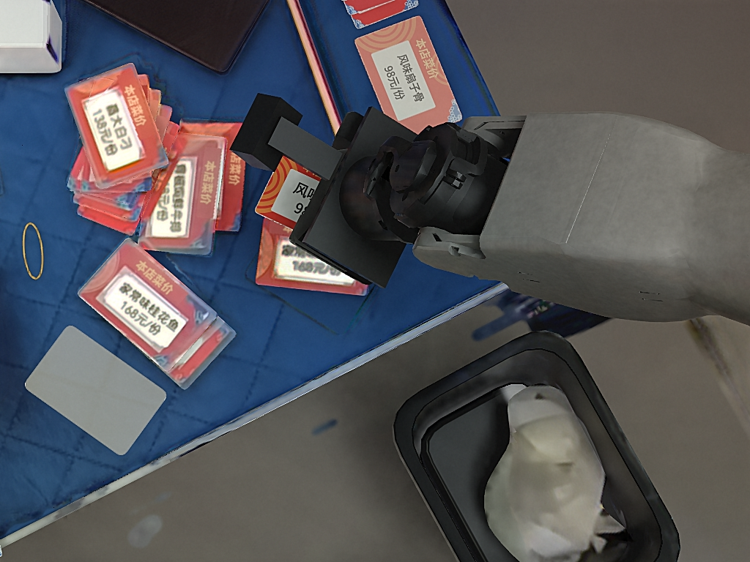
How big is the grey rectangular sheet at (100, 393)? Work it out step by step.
Actual span ≈ 9.5 cm
Edges: (45, 354), (145, 425)
Span in pixels = √((145 − 45)² + (425 − 354)²) = 123 px
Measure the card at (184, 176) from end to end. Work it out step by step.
Actual span ≈ 9.5 cm
Edges: (174, 252), (190, 133)
Span in pixels = √((190 − 174)² + (252 − 133)²) = 120 px
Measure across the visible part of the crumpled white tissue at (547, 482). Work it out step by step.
Actual span ≈ 13.5 cm
Edges: (484, 507), (600, 463)
Span in pixels = √((600 − 484)² + (507 − 463)²) = 124 px
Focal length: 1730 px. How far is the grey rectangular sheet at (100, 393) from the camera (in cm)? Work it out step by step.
Distance from the camera = focal length × actual span / span in pixels = 1730 × 9.5 / 123 = 133.6 cm
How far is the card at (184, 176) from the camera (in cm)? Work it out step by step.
Distance from the camera = focal length × actual span / span in pixels = 1730 × 9.5 / 120 = 137.0 cm
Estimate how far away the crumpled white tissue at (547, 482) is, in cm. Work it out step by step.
Distance from the camera = focal length × actual span / span in pixels = 1730 × 13.5 / 124 = 188.3 cm
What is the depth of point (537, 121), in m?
0.995
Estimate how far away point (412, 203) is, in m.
1.006
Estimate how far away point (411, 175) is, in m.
1.015
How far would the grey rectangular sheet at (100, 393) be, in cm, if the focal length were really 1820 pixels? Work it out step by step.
Distance from the camera = focal length × actual span / span in pixels = 1820 × 9.5 / 123 = 140.6 cm
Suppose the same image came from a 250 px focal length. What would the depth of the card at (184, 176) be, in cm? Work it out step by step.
Distance from the camera = focal length × actual span / span in pixels = 250 × 9.5 / 120 = 19.8 cm
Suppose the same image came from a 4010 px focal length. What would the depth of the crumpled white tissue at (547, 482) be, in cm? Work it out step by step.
Distance from the camera = focal length × actual span / span in pixels = 4010 × 13.5 / 124 = 436.6 cm
